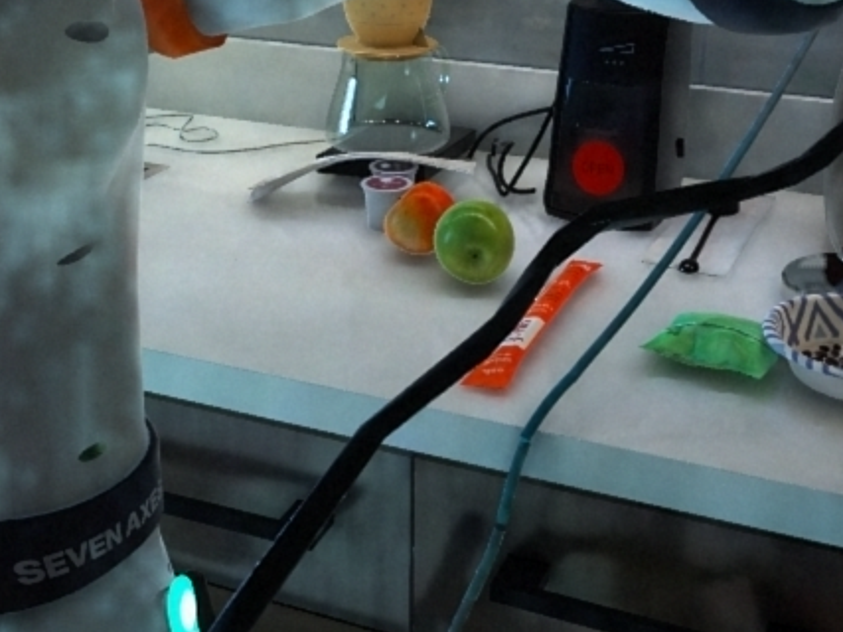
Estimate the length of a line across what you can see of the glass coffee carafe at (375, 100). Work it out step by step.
Actual size ≈ 12.2 cm
Opposite edges: (332, 100), (443, 100)
Size in the image = 443 - 332 = 111 px
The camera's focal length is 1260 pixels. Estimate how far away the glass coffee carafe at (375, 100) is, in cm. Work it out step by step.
Depth = focal length · actual size / size in the image = 1260 · 12.2 / 111 = 138.5 cm
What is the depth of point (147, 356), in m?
0.990
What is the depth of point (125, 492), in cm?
52.8
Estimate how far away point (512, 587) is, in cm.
89.2
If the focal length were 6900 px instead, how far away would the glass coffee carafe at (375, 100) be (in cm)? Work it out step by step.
Depth = focal length · actual size / size in the image = 6900 · 12.2 / 111 = 758.4 cm
